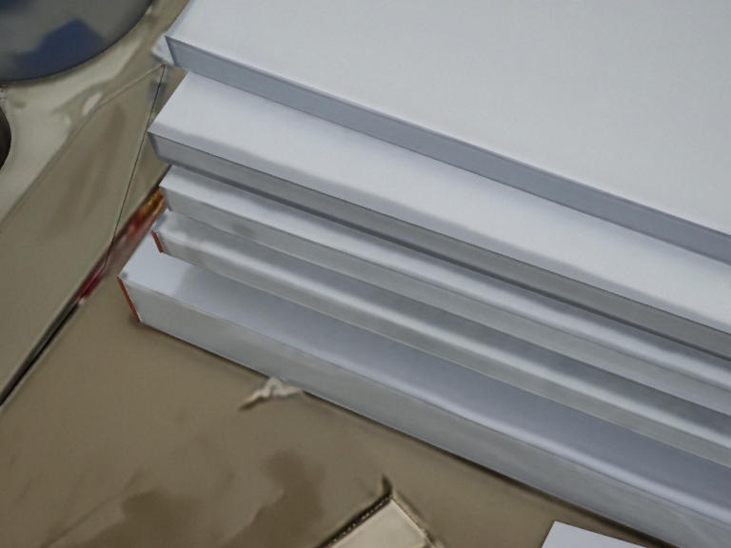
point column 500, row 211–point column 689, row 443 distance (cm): 10.5
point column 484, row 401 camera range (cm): 63.0
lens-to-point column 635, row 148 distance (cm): 53.1
